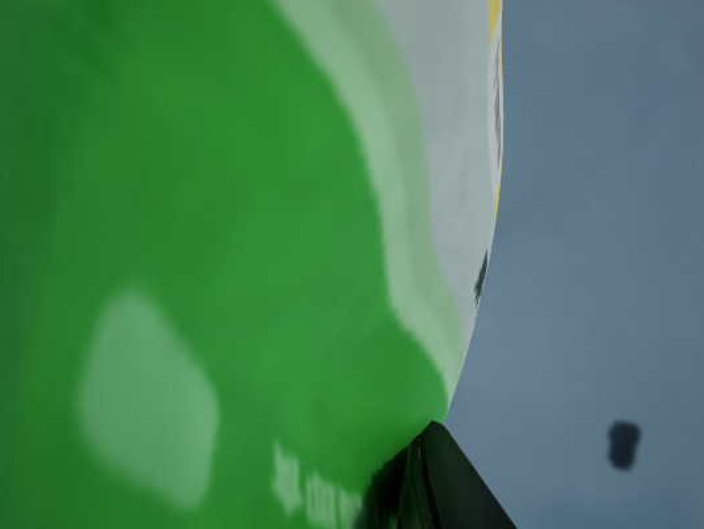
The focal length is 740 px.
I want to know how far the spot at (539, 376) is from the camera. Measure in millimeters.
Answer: Approximately 269 mm
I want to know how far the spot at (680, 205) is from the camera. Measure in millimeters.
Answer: Approximately 295 mm
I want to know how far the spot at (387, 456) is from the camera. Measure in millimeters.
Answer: Approximately 85 mm
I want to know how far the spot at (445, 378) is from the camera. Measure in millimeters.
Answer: Approximately 97 mm
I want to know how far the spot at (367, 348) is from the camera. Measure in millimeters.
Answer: Approximately 74 mm
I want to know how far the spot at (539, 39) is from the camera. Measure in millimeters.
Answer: Approximately 338 mm
